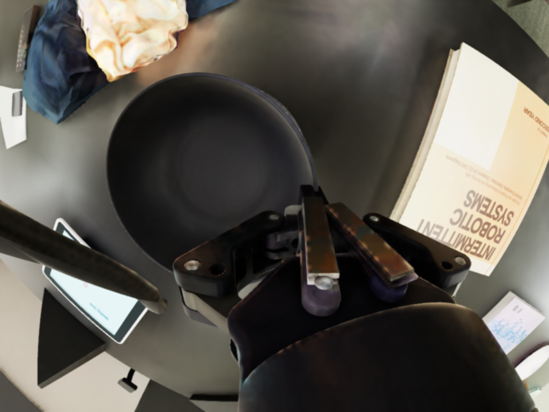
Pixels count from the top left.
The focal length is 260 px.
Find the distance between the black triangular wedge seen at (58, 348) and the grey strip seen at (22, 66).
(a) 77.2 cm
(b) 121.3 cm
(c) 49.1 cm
(a)
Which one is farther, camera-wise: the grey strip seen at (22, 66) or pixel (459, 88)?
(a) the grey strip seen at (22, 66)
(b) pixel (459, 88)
(a)
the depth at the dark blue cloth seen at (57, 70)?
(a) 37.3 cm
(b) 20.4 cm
(b)
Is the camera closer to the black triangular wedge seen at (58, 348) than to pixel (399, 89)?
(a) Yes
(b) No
(b)
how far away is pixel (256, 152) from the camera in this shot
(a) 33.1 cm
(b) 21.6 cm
(b)
